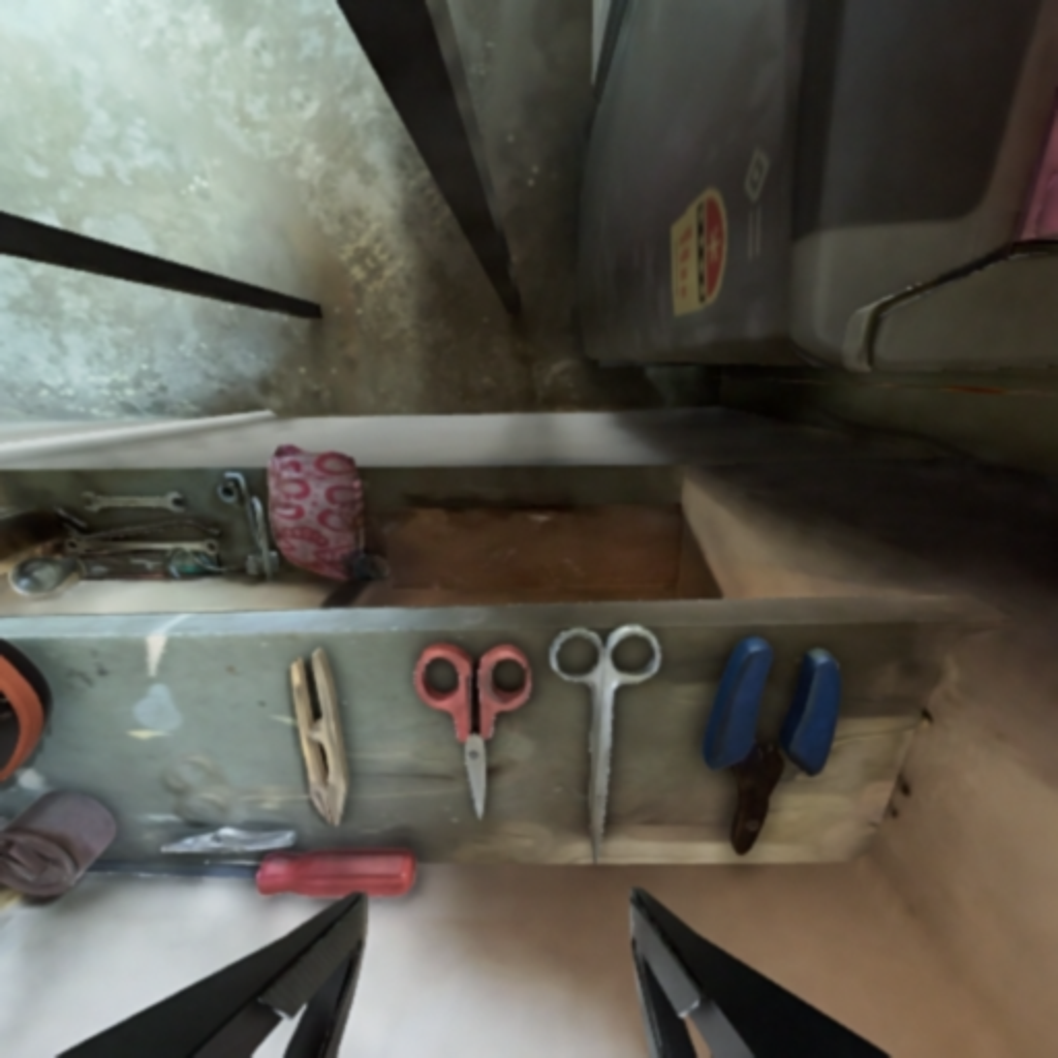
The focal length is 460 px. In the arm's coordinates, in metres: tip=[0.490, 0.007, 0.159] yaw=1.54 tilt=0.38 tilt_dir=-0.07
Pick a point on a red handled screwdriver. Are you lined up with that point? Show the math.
Red handled screwdriver: at (387, 868)
Where the gripper would land: (518, 654)
Error right in the picture ≈ -0.082 m
Error up in the picture ≈ -0.145 m
Picture right, in the arm's axes = (cos(yaw), sin(yaw)) = (cos(1.54), sin(1.54)) = (0.031, 1.000)
Picture up, in the arm's axes = (-sin(yaw), cos(yaw)) = (-1.000, 0.031)
Move = error right × picture right + error up × picture up = -0.082 × (0.031, 1.000) + (-0.145) × (-1.000, 0.031) = (0.142, -0.086) m
New position = tip + move = (0.490, 0.007) + (0.142, -0.086) = (0.632, -0.079) m
Distance to move = √(0.142² + (-0.086)²) = 0.166 m
Lined up (within 0.02 m)? 0.166 ≥ 0.02, so no
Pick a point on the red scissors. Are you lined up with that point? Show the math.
Red scissors: at (476, 757)
Where the gripper would land: (518, 654)
Error right in the picture ≈ -0.025 m
Error up in the picture ≈ -0.067 m
Picture right, in the arm's axes = (cos(yaw), sin(yaw)) = (cos(1.54), sin(1.54)) = (0.031, 1.000)
Picture up, in the arm's axes = (-sin(yaw), cos(yaw)) = (-1.000, 0.031)
Move = error right × picture right + error up × picture up = -0.025 × (0.031, 1.000) + (-0.067) × (-1.000, 0.031) = (0.066, -0.027) m
New position = tip + move = (0.490, 0.007) + (0.066, -0.027) = (0.556, -0.020) m
Distance to move = √(0.066² + (-0.027)²) = 0.071 m
Lined up (within 0.02 m)? 0.071 ≥ 0.02, so no
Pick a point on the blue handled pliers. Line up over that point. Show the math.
Blue handled pliers: at (747, 761)
Where the gripper would land: (518, 654)
Error right in the picture ≈ 0.133 m
Error up in the picture ≈ -0.063 m
Picture right, in the arm's axes = (cos(yaw), sin(yaw)) = (cos(1.54), sin(1.54)) = (0.031, 1.000)
Picture up, in the arm's axes = (-sin(yaw), cos(yaw)) = (-1.000, 0.031)
Move = error right × picture right + error up × picture up = 0.133 × (0.031, 1.000) + (-0.063) × (-1.000, 0.031) = (0.067, 0.131) m
New position = tip + move = (0.490, 0.007) + (0.067, 0.131) = (0.557, 0.138) m
Distance to move = √(0.067² + 0.131²) = 0.147 m
Lined up before moving (within 0.02 m)? 0.147 ≥ 0.02, so no
